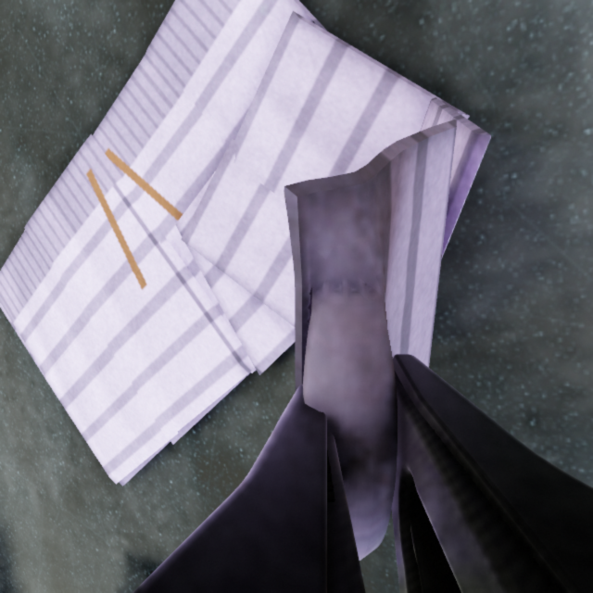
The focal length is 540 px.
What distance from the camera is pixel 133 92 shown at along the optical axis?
28.7 centimetres

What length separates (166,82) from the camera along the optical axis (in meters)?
0.28

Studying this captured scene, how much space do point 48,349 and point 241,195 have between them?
0.602ft

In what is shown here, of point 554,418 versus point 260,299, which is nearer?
point 554,418

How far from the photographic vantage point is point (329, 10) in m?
0.23

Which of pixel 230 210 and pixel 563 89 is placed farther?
pixel 230 210

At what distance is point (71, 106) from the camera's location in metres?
0.32

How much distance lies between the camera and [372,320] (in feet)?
0.24

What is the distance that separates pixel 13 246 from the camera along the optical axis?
0.37m

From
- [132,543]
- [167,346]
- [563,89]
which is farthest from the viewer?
[132,543]

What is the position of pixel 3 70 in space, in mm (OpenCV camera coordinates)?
(-186, -143, 343)

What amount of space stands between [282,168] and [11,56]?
0.705 feet

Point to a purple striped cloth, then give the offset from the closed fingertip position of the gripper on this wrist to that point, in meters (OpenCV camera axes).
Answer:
[127,305], offset (-0.104, -0.014, 0.223)

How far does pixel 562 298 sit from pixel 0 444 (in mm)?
416

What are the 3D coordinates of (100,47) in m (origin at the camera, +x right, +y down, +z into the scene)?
(-0.109, -0.138, 0.301)

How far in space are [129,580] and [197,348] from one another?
201 millimetres

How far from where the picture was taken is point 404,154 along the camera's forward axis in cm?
10.3

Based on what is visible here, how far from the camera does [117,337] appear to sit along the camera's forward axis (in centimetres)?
31.6
